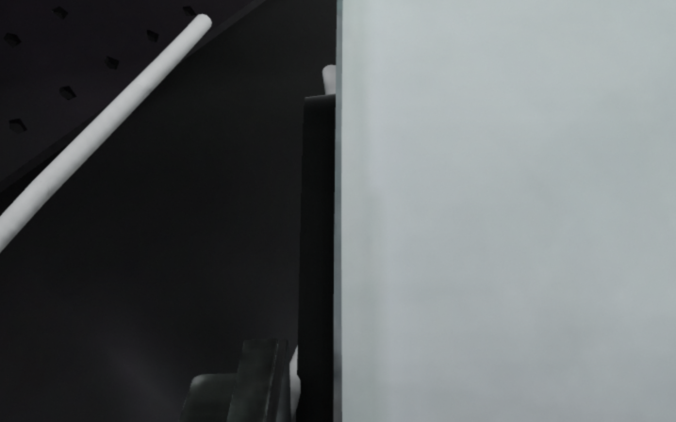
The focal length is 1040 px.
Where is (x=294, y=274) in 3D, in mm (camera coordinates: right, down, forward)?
(-16, 24, 385)

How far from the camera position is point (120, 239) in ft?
1.146

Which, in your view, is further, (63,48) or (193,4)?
(193,4)

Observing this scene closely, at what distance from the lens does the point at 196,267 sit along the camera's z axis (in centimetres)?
36.1

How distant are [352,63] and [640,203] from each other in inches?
2.00

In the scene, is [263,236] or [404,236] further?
[263,236]

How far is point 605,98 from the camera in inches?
6.58

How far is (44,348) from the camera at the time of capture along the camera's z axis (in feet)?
1.024

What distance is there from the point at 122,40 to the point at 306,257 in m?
0.225

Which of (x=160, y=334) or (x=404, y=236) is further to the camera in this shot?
(x=160, y=334)

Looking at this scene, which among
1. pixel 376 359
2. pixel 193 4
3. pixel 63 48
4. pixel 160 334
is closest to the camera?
pixel 376 359

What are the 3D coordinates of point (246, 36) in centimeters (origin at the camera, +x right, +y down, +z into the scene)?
(-3.9, -7.5, 44.3)

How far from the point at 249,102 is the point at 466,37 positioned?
256mm

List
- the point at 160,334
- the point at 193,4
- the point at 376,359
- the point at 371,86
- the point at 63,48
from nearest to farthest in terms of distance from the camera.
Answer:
the point at 376,359
the point at 371,86
the point at 160,334
the point at 63,48
the point at 193,4

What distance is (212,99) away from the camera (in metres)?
0.411

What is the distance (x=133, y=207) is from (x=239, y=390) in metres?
0.234

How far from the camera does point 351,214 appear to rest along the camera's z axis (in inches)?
6.14

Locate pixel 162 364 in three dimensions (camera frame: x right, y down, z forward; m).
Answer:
(-0.056, 0.049, 0.332)

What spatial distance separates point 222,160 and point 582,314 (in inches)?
10.29

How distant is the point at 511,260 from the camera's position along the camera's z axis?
153 mm

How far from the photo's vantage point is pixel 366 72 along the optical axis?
6.63 inches

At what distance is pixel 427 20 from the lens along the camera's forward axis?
17.4 cm

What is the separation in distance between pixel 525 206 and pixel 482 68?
0.026m
